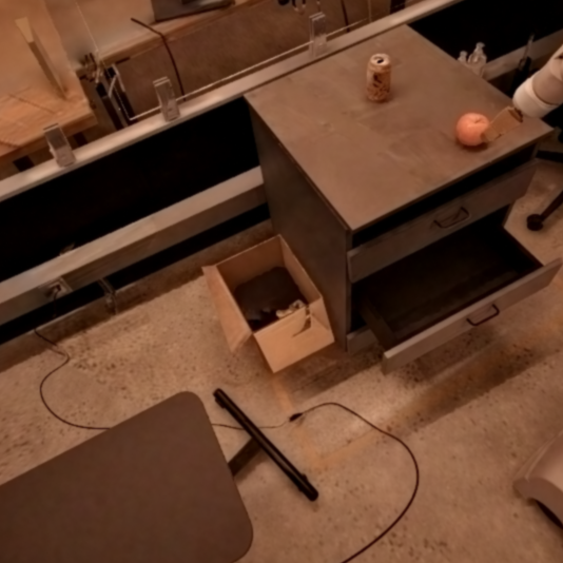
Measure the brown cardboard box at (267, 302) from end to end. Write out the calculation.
Real size: about 43.7 cm
Edges: (245, 250), (293, 363)
Size in the image = sqrt((293 - 245)^2 + (363 - 250)^2) = 123 px
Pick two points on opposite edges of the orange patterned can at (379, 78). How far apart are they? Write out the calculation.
Real size: about 12.5 cm
Edges: (379, 53), (379, 99)
Size in the image = 99 - 53 = 46 px
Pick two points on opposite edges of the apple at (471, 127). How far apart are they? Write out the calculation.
Real size: about 7.9 cm
Edges: (466, 144), (476, 113)
Size in the image = sqrt((476 - 466)^2 + (144 - 113)^2) = 33 px
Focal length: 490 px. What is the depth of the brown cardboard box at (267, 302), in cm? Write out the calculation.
Depth = focal length * real size / size in the image = 490 * 43.7 / 123 = 174.1 cm
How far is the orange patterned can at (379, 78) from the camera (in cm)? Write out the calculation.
Depth = focal length * real size / size in the image = 490 * 12.5 / 46 = 133.2 cm
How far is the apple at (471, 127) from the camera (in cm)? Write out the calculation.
Depth = focal length * real size / size in the image = 490 * 7.9 / 33 = 117.3 cm
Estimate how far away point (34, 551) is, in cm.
105.0
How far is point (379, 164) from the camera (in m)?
1.27
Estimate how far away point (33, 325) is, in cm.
204.6
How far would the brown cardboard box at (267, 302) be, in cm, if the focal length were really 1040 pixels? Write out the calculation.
Depth = focal length * real size / size in the image = 1040 * 43.7 / 123 = 369.5 cm
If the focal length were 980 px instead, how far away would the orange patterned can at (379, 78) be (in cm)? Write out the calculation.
Depth = focal length * real size / size in the image = 980 * 12.5 / 46 = 266.3 cm
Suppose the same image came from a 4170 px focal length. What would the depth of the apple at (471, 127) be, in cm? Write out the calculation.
Depth = focal length * real size / size in the image = 4170 * 7.9 / 33 = 998.3 cm
